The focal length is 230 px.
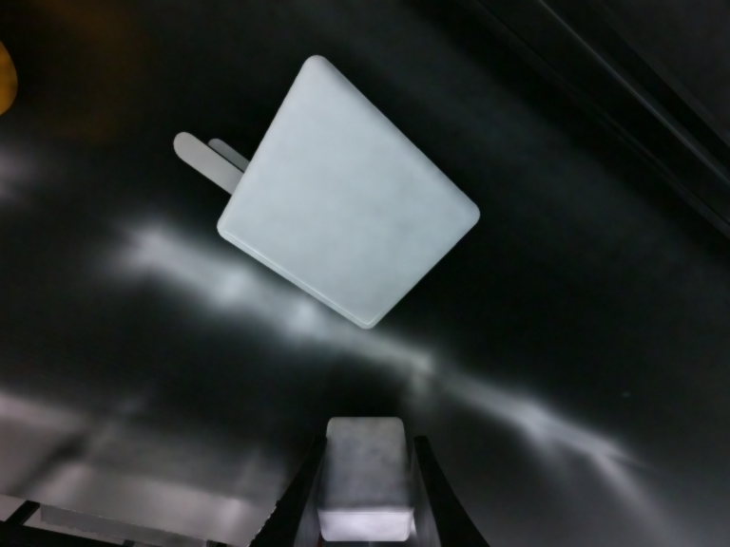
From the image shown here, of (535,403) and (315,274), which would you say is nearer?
(315,274)

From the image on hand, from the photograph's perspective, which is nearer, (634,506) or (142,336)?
(142,336)

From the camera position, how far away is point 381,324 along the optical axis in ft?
0.323

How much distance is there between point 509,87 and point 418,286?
6.5 cm

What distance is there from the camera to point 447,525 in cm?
6.5

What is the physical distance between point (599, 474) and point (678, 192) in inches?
6.79

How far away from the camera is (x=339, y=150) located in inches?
2.01

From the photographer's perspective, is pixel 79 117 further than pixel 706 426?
No

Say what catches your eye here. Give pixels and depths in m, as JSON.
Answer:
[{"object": "white charger", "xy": [374, 193], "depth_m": 0.055}, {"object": "white cube", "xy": [375, 504], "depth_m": 0.081}]

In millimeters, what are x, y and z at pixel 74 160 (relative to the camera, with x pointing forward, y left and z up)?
(73, 90, 35)

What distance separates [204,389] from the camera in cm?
11.4

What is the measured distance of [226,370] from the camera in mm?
109

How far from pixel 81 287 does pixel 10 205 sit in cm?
3.2

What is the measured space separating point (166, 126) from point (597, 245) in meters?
0.147

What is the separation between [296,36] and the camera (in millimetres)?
61

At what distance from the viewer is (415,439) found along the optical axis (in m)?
0.098

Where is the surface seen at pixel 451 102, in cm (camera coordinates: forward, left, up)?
(6.7, -2.5, 4.9)

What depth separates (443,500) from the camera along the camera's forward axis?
72 millimetres
